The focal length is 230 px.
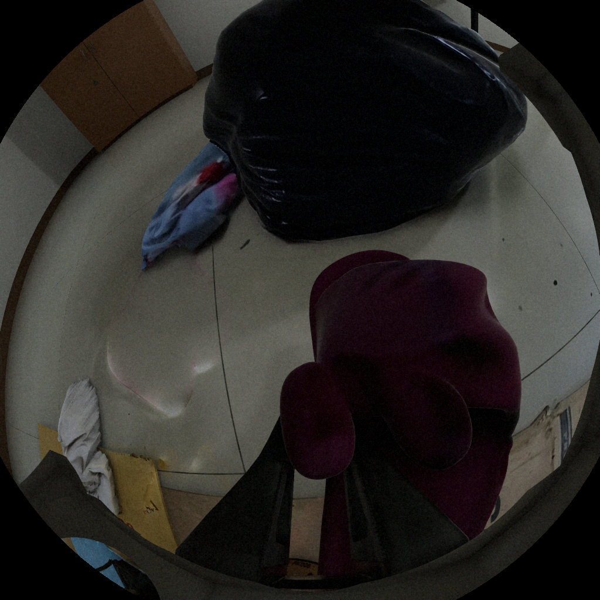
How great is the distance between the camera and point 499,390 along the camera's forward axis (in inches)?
1.99

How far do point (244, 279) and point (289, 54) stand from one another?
0.956 feet

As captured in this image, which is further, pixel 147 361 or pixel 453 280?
pixel 147 361

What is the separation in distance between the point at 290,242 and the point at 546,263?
0.392 meters

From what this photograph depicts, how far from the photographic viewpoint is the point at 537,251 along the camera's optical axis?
21.1 cm

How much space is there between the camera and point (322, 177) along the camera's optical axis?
0.706 feet

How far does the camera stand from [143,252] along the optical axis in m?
0.334

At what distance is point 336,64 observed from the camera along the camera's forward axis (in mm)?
152

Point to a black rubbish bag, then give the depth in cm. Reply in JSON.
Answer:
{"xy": [336, 125], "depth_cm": 17.6}

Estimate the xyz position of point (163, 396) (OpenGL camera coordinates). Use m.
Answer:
(-0.196, -0.139, -0.275)

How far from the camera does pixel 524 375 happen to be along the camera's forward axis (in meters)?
0.171

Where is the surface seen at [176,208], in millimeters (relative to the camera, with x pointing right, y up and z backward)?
(-201, 149, -321)

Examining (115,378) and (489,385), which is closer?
(489,385)

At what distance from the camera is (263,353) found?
0.264m

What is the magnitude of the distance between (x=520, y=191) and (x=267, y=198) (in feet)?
1.447

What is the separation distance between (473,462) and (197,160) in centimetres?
57.6

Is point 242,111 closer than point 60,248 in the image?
Yes

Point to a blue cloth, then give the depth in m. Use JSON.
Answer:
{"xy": [210, 196], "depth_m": 0.336}

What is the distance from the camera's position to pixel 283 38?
0.442ft
